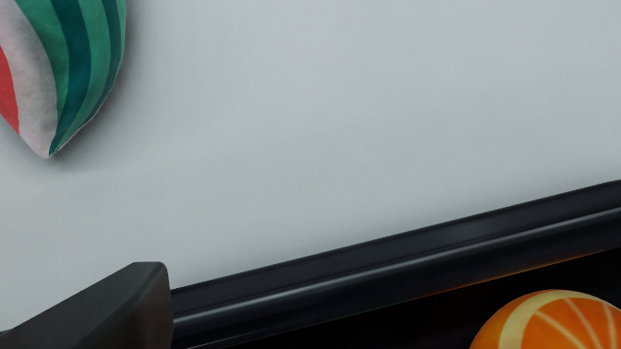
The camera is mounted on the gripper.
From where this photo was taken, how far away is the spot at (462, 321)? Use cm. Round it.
22

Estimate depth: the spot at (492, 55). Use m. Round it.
0.23

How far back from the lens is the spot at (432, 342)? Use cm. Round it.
22

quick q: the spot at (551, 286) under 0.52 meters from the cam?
Yes.

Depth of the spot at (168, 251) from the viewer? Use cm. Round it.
22

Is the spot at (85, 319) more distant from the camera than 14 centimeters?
No.

